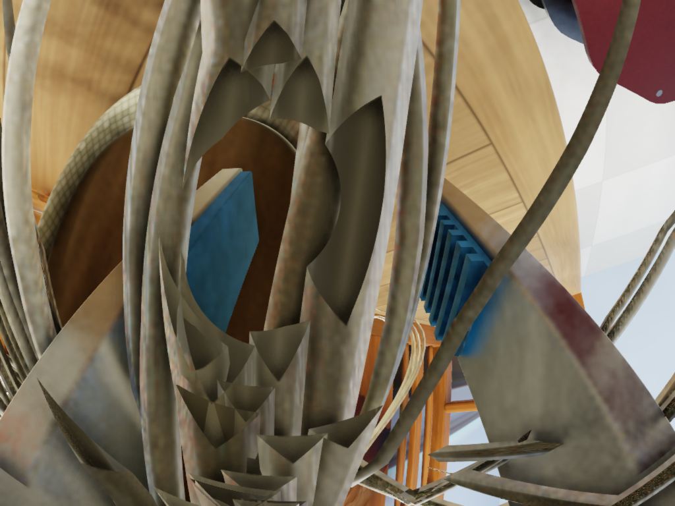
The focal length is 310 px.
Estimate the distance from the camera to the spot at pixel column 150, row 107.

about 0.8 in

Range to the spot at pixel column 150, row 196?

about 0.9 in

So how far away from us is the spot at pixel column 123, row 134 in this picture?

about 6.6 in

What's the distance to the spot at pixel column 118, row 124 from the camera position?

about 6.5 in

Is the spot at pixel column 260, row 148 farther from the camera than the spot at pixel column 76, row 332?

yes

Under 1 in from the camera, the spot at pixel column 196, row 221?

no

